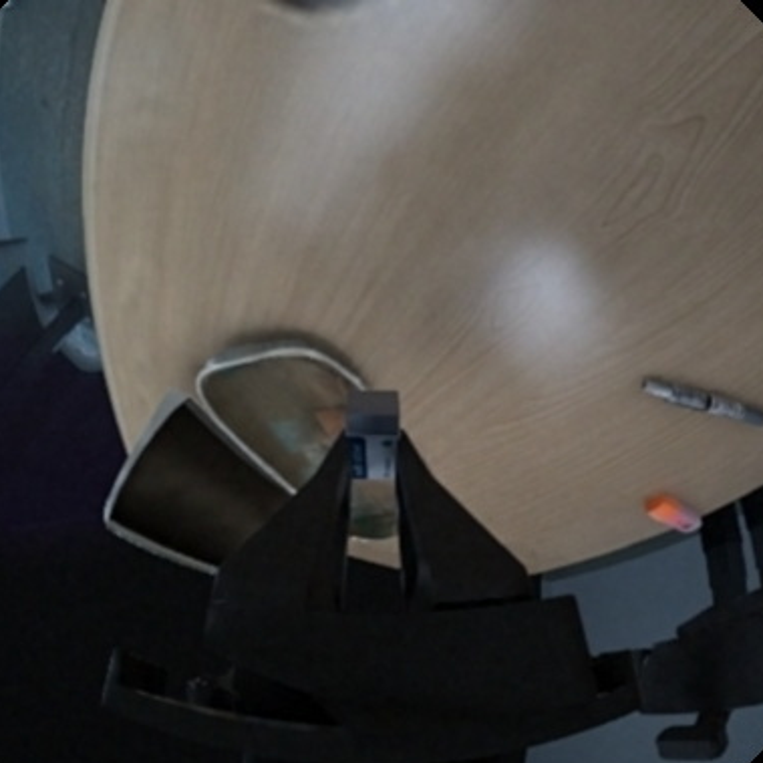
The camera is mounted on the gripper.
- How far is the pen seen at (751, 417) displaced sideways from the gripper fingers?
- It's 247mm right.
